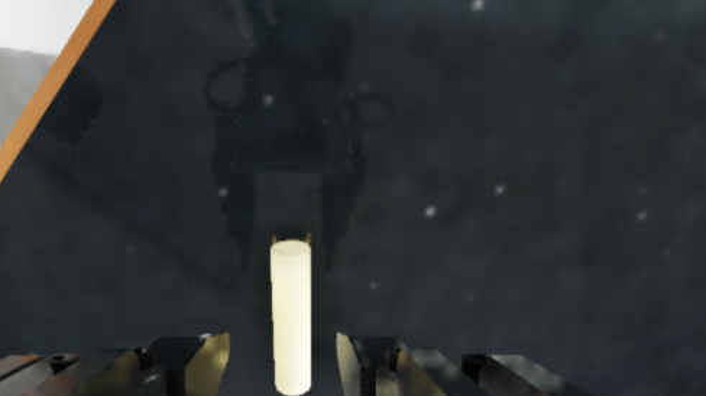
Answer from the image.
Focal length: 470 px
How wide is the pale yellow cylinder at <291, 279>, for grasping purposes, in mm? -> 14mm.
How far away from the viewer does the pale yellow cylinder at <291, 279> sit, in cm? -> 16.1cm.
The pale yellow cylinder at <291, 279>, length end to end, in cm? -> 6.0cm.
